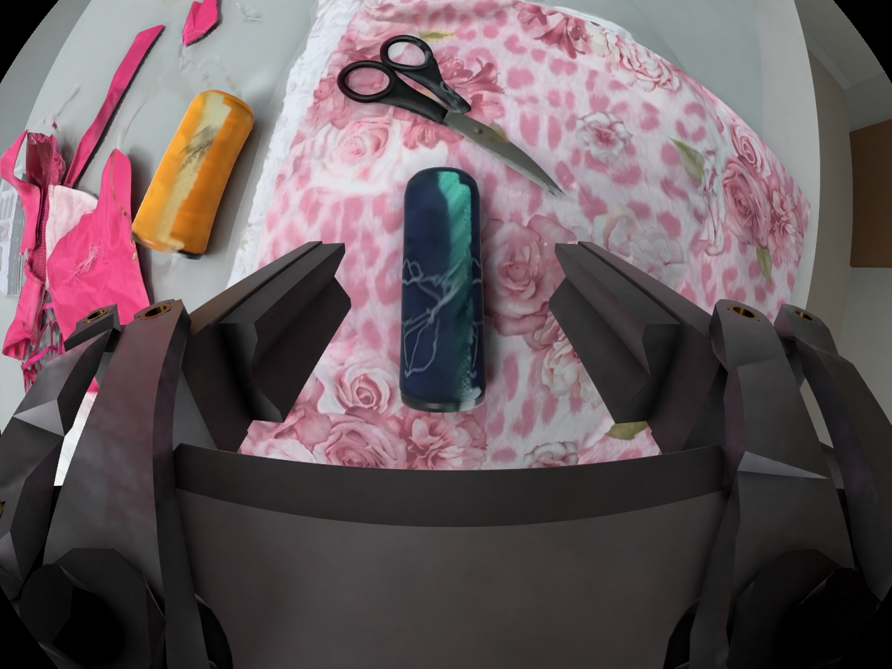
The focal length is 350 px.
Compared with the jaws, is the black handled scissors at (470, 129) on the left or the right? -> Right
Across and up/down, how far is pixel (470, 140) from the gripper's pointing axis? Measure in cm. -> Right by 1.1 centimeters and up by 4.6 centimeters
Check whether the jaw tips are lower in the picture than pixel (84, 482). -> No
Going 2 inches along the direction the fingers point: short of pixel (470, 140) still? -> Yes
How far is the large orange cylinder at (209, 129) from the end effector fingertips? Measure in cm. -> 15.2 centimeters
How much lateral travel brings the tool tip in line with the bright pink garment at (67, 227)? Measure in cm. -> Left by 33.0 centimeters
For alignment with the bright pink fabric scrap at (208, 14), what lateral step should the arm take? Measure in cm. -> Left by 18.8 centimeters
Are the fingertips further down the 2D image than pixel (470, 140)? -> Yes
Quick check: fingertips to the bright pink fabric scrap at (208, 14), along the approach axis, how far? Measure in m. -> 0.135 meters
